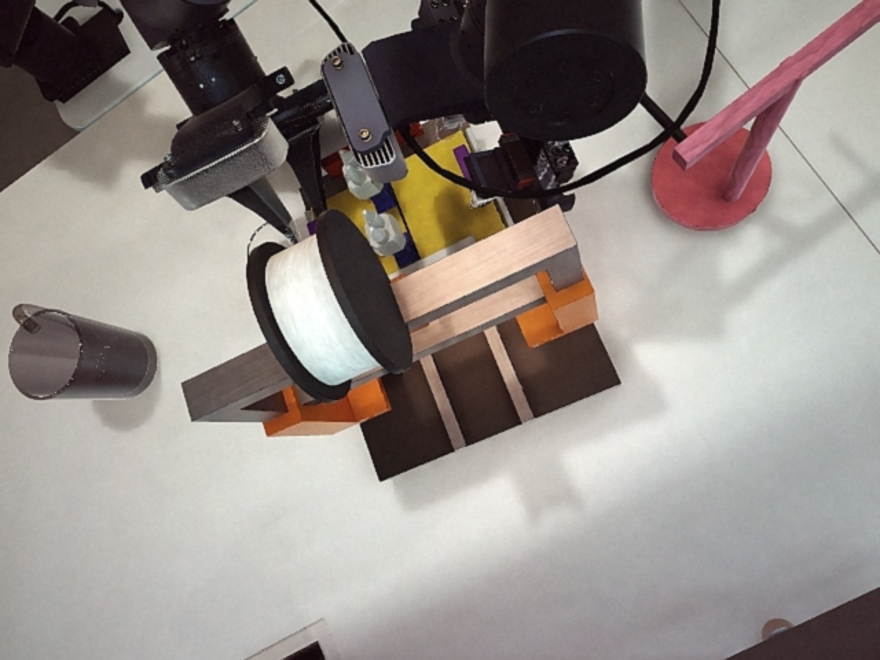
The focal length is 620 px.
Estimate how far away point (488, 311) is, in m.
0.34
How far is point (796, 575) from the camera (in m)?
0.42
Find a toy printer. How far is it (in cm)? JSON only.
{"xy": [481, 312], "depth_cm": 34.0}
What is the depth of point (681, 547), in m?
0.45
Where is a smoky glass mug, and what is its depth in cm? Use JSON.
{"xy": [103, 360], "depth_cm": 52.0}
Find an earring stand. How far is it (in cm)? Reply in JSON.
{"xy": [717, 187], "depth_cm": 46.6}
